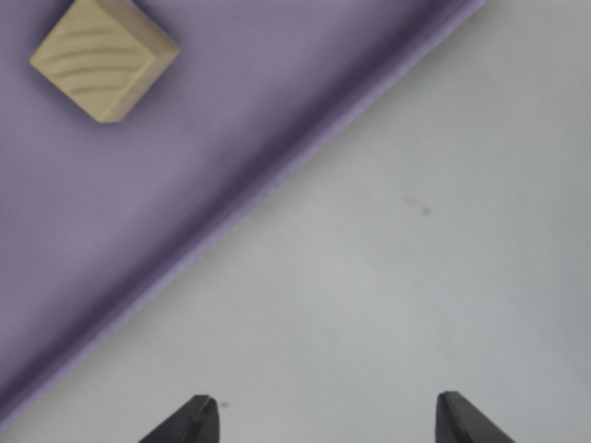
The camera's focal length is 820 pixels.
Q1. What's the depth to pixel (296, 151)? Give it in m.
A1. 0.205 m

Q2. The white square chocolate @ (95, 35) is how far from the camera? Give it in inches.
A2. 7.7 in

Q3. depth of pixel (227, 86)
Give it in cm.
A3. 21.3 cm

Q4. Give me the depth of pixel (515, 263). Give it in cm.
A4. 22.6 cm

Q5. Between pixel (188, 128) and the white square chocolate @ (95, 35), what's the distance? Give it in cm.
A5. 3.5 cm

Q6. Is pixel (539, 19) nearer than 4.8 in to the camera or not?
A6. No

